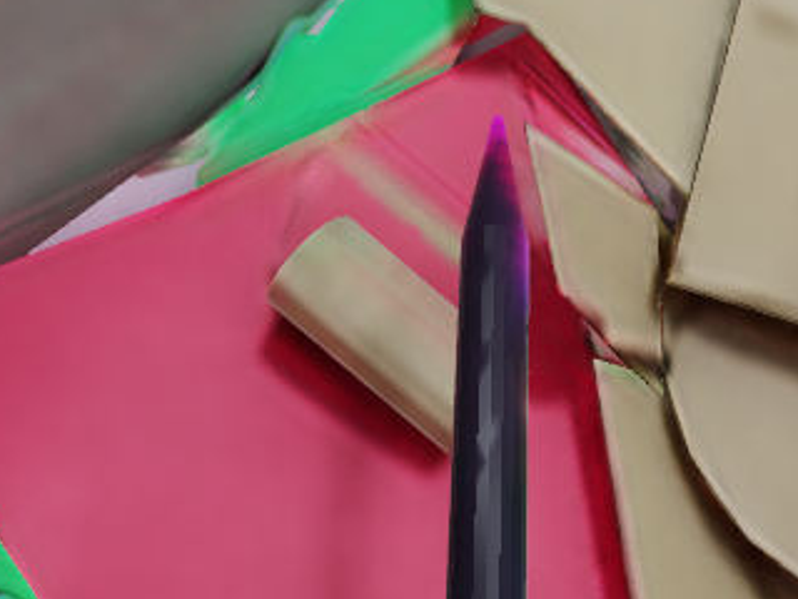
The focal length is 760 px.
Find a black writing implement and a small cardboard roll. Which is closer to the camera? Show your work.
Black writing implement: at (499, 383), depth ≈ 11.0 cm
Small cardboard roll: at (330, 273), depth ≈ 20.2 cm
Depths: 11.0 < 20.2
Closer: black writing implement
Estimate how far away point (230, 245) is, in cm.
23.0
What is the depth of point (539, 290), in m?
0.262
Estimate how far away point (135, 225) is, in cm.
21.9
